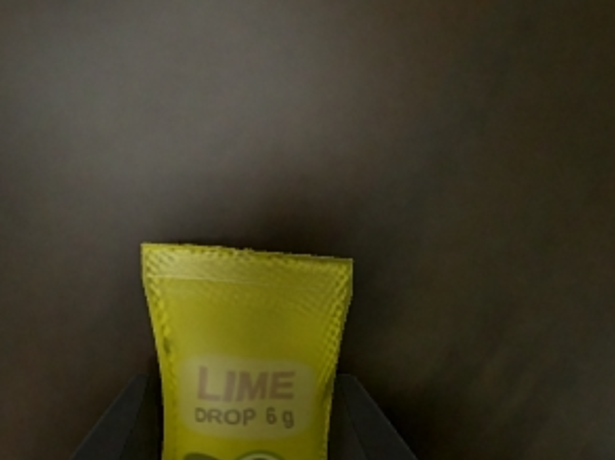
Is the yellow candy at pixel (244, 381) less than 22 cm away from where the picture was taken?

yep

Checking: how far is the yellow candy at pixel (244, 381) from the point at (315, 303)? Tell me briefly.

Around 1.8 cm, point to point.

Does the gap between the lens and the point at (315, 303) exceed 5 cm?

yep

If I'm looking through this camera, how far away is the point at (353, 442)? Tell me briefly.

The point at (353, 442) sits about 8.9 cm away.

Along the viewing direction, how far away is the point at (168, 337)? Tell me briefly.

The point at (168, 337) sits about 10.3 cm away.

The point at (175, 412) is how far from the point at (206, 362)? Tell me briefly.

I'd say 1.0 cm.

